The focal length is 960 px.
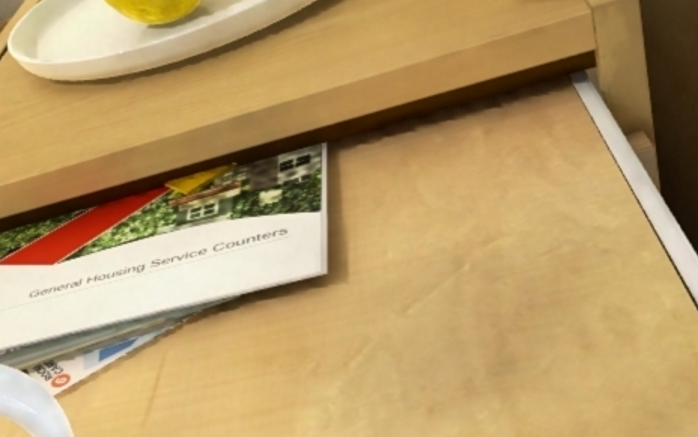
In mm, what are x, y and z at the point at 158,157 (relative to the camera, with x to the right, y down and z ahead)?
(-93, -30, 461)

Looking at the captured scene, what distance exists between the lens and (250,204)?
0.43m

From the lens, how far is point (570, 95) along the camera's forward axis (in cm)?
45.4

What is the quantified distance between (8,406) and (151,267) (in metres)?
0.20

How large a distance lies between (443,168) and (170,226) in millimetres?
125

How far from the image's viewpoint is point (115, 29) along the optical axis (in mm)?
611

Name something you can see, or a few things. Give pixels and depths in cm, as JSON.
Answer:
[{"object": "flat grey-green rectangle", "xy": [77, 344], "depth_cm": 37.5}]

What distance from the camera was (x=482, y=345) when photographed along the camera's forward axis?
32.1cm

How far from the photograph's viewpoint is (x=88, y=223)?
1.533 feet

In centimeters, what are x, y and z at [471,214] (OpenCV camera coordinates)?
(4.7, -0.1, 39.1)

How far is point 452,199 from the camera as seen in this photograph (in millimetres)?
405

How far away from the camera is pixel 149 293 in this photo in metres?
0.39

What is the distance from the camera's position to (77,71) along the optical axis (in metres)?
0.54
